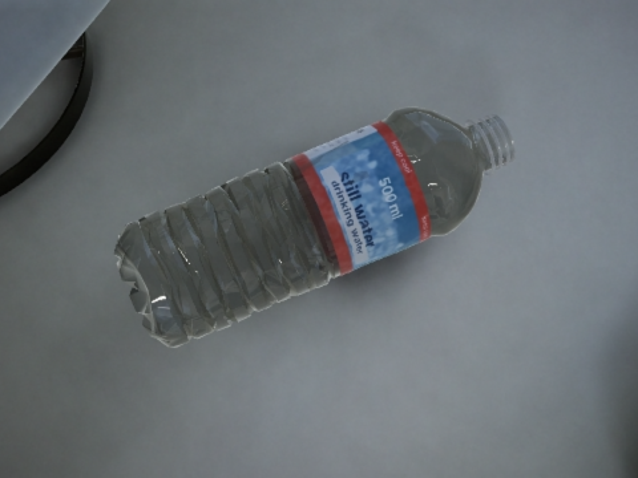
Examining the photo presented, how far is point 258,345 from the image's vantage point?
0.416m

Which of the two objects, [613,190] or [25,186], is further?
[25,186]

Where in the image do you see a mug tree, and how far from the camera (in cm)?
(29, 169), 46.3 cm

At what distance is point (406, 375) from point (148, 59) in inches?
9.55

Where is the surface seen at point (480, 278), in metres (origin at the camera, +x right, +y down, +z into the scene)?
(0.081, 0.020, 0.421)

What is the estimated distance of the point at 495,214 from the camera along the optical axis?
1.429ft

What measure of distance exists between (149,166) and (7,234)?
8.5cm

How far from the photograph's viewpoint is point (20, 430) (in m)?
0.408

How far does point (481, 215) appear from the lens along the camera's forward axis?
0.436 meters

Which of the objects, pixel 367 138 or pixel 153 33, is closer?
pixel 367 138

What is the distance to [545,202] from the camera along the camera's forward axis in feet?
1.431

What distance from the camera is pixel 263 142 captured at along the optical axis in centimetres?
46.6

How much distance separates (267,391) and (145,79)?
203 mm

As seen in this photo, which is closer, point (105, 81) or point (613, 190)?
point (613, 190)

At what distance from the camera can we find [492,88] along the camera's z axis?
0.468 m

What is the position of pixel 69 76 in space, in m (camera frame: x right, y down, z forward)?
(-0.148, -0.097, 0.496)

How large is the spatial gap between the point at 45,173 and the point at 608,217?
0.997 feet

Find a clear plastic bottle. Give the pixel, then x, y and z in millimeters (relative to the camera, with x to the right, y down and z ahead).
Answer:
(326, 189), at (3, -22, 378)

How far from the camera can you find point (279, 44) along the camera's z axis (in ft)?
1.618
